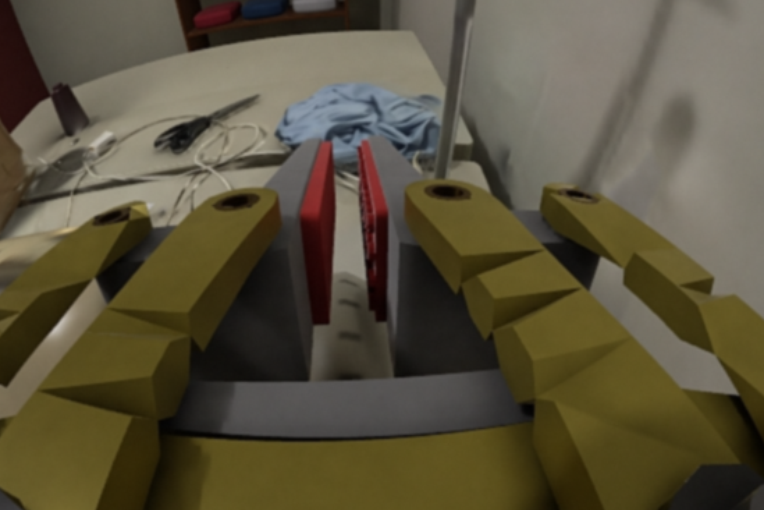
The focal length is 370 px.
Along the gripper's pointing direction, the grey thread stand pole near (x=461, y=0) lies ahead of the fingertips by 213 millimeters.
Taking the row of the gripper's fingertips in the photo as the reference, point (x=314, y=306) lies below it.
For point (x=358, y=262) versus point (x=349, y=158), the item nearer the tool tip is point (x=358, y=262).
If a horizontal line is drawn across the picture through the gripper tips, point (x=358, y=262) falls below it.
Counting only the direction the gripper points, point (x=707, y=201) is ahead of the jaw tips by 103 millimeters.
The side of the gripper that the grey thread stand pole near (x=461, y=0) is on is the right.
